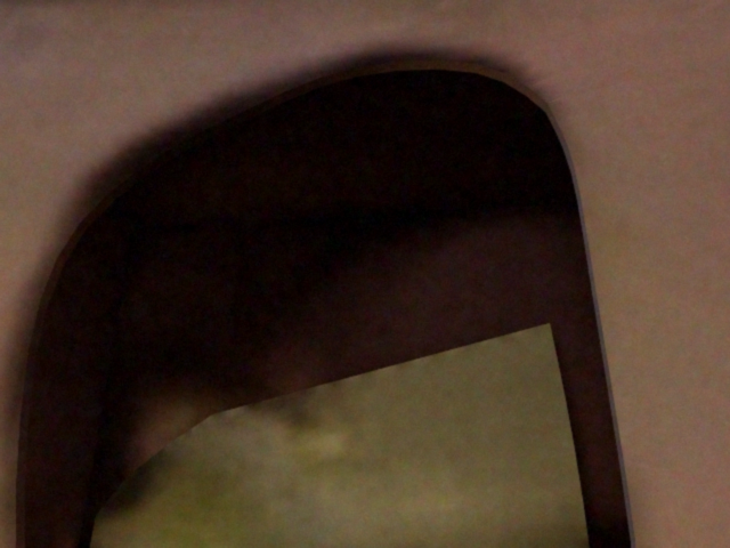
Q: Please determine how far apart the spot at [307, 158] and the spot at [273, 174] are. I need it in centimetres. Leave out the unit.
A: 2.6
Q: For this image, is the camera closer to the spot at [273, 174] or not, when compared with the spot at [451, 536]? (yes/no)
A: no
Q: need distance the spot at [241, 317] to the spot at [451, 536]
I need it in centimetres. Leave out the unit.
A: 17.5
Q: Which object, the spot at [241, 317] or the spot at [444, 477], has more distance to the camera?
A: spot at [241, 317]
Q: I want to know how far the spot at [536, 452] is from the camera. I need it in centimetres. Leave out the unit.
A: 34.3
